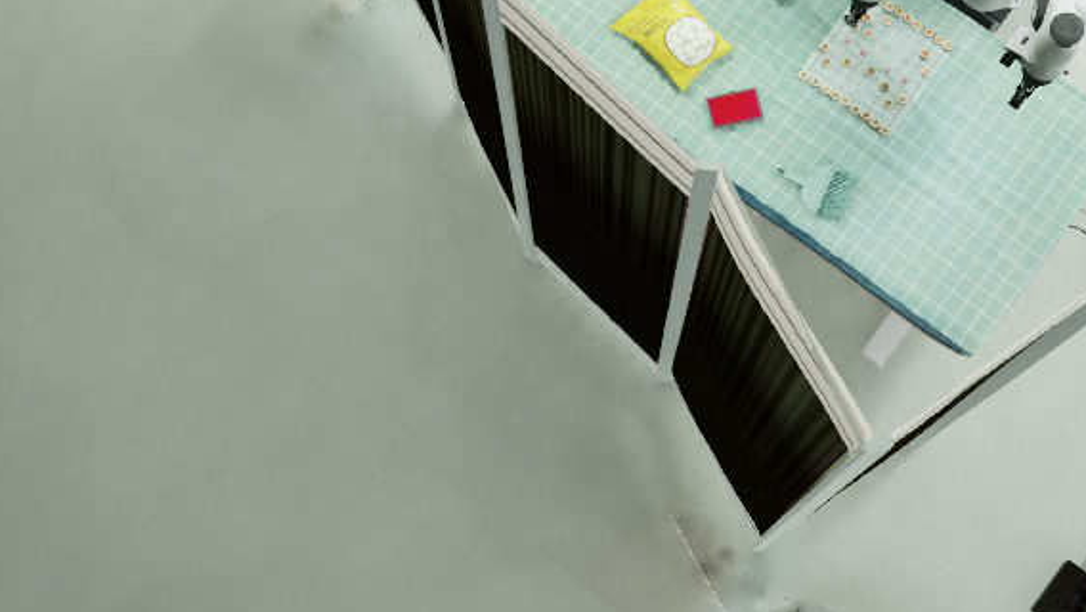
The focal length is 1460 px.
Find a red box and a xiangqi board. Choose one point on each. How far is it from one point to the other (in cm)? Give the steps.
Red box: pixel (742, 104), depth ≈ 352.7 cm
Xiangqi board: pixel (891, 67), depth ≈ 356.4 cm
Difference across the image ≈ 37.8 cm
Depth difference = 356.4 - 352.7 = 3.7 cm
Total distance = sqrt(difference across the image^2 + depth difference^2) = sqrt(37.8^2 + 3.7^2) = 38.0 cm
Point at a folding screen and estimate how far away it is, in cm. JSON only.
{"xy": [723, 291], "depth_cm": 275.4}
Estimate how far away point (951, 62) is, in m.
3.568
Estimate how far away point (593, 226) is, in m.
3.302
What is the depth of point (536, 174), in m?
3.374
